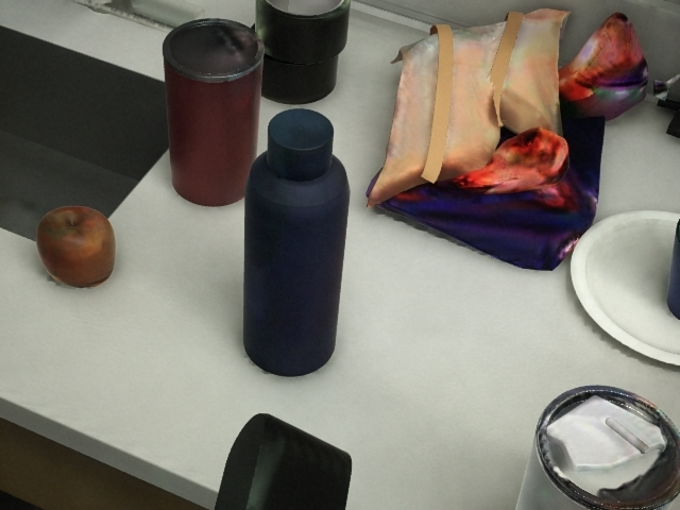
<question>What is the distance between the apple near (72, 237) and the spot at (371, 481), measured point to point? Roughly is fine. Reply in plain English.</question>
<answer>Around 30 cm, point to point.</answer>
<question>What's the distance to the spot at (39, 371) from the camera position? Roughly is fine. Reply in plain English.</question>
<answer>Close to 87 cm.</answer>
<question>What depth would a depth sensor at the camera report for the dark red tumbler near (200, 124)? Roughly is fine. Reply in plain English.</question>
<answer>Roughly 94 cm.</answer>
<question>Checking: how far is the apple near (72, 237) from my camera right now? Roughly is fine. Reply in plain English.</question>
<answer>About 89 cm.</answer>
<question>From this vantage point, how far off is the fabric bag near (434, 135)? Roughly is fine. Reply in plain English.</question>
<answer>It's about 102 cm away.</answer>
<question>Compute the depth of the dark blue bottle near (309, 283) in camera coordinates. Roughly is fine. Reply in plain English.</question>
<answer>80 cm, roughly.</answer>
